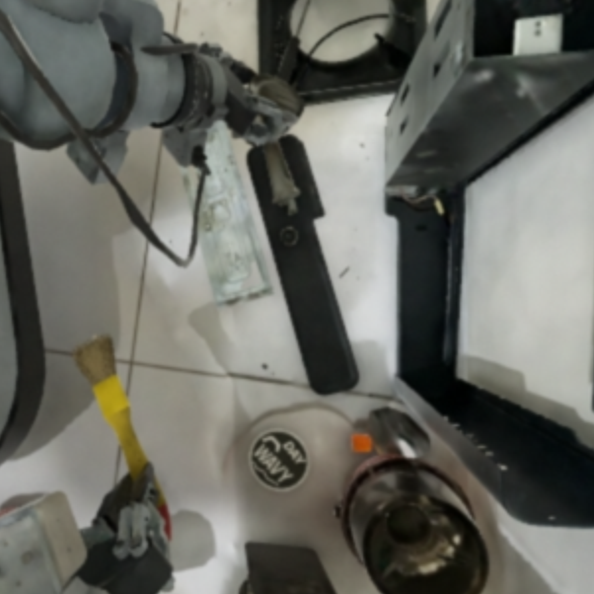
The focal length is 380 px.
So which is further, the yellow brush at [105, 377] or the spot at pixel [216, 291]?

spot at pixel [216, 291]

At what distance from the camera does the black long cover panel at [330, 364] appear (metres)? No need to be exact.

0.49

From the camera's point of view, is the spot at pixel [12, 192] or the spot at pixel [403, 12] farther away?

spot at pixel [403, 12]

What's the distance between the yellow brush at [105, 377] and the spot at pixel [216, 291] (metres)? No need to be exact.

0.20

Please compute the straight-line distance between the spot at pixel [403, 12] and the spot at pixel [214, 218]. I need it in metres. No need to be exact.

0.36

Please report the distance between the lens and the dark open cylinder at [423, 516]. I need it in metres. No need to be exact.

0.41

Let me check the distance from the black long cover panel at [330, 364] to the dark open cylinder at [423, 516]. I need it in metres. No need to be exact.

0.18

